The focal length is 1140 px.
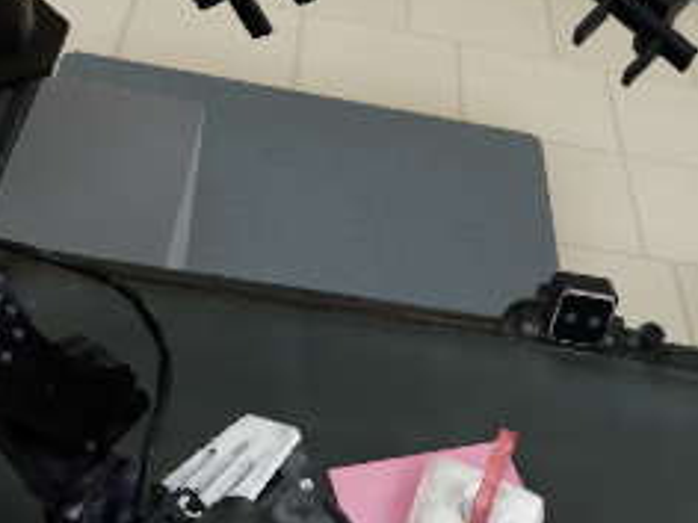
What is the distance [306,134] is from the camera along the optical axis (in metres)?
2.18

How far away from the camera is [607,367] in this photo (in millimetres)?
812

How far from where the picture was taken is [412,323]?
2.654 feet

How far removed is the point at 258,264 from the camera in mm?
1905

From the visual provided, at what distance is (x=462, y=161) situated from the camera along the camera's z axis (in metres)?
2.21

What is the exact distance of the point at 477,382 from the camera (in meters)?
0.78

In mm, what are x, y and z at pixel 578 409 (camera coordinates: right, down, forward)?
(159, 103, 779)

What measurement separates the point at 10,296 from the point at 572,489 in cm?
44.1

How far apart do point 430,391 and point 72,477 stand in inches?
14.96

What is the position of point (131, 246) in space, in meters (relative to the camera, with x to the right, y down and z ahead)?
(-0.217, -0.015, 1.176)

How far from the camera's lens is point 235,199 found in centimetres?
200.9

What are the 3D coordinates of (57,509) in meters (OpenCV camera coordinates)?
(-0.102, 0.088, 0.418)

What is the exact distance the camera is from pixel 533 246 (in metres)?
2.06

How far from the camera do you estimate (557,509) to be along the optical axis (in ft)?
2.35
